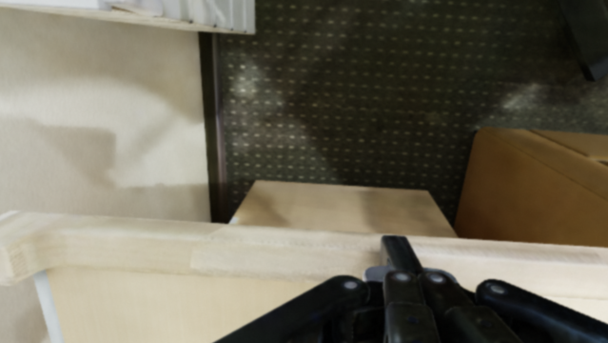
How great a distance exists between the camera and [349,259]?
168 mm

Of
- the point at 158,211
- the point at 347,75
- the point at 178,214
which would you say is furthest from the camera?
the point at 347,75

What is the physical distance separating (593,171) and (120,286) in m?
0.571

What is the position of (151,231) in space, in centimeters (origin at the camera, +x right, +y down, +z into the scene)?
(-7.3, 3.0, 17.9)

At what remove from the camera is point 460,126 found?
0.824 metres

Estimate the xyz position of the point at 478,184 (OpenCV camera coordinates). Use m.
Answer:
(0.359, 0.028, 0.709)

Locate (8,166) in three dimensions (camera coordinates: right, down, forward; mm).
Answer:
(-240, -3, 314)

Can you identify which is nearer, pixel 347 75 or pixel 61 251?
pixel 61 251

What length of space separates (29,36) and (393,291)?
0.375 meters

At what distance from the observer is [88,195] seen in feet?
1.353

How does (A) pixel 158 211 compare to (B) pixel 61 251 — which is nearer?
(B) pixel 61 251

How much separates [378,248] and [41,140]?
33.2 centimetres

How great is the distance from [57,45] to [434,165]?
2.455ft

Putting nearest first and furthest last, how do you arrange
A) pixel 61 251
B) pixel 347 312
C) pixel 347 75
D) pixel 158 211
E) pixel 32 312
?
pixel 347 312, pixel 61 251, pixel 32 312, pixel 158 211, pixel 347 75

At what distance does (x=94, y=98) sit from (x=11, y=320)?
0.230 m

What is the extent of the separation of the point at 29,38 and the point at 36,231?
0.236m

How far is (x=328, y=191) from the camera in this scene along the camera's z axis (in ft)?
2.494

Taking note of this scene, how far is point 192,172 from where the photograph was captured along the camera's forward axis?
70.7 centimetres

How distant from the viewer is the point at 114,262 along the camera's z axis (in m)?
0.180

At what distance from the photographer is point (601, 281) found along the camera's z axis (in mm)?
160

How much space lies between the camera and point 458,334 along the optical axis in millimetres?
88

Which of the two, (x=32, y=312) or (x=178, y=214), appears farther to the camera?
(x=178, y=214)

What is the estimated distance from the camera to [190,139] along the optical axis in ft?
2.266
